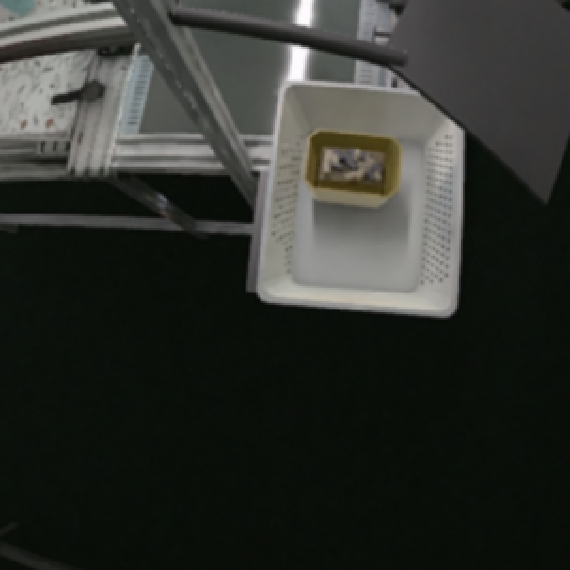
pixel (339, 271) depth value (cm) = 64.6
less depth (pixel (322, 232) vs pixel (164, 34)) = pixel (164, 34)
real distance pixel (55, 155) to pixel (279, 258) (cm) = 49.8
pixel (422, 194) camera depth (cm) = 64.2
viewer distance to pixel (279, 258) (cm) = 60.6
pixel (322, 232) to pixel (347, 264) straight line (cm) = 5.8
